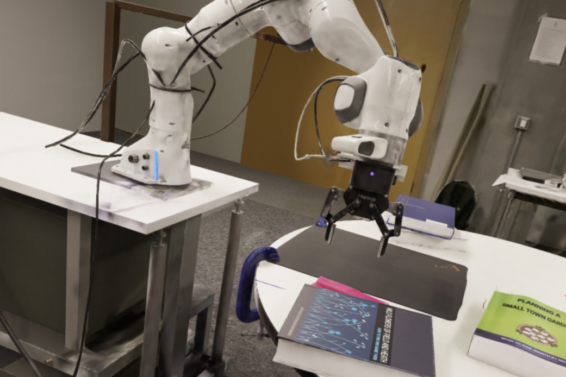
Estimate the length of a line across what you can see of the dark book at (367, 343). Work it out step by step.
True size: about 23.5 cm
Endpoints: (284, 320), (434, 362)
Size in the image = sqrt((434 - 284)^2 + (362 - 320)^2) = 156 px
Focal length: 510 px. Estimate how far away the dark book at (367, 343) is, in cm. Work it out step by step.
Distance from the camera = focal length * true size / size in the image = 510 * 23.5 / 156 = 76.8 cm
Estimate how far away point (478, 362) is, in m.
0.890
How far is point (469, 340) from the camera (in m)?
0.959
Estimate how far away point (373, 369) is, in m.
0.750
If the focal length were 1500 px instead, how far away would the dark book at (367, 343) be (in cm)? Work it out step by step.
Distance from the camera = focal length * true size / size in the image = 1500 * 23.5 / 156 = 226.0 cm
